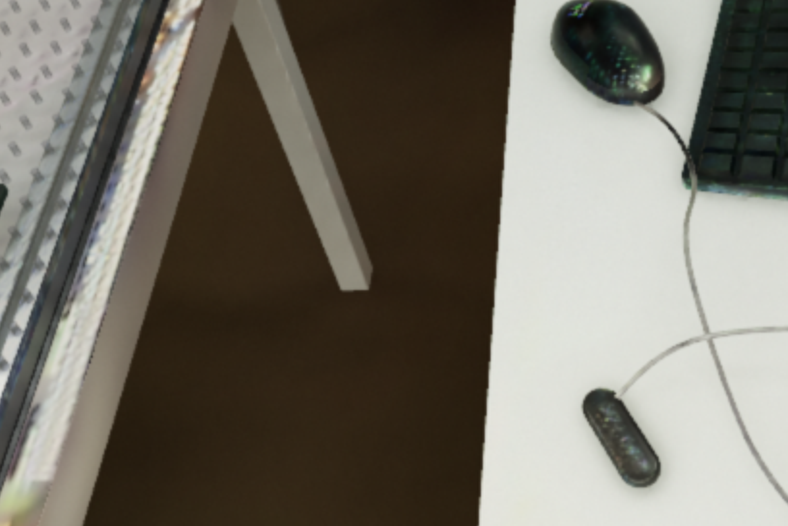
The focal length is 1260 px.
The estimated width of the mouse at pixel <601, 64> is 2.4 inches.
The estimated depth of the mouse at pixel <601, 64> from the camera is 34.0 inches.
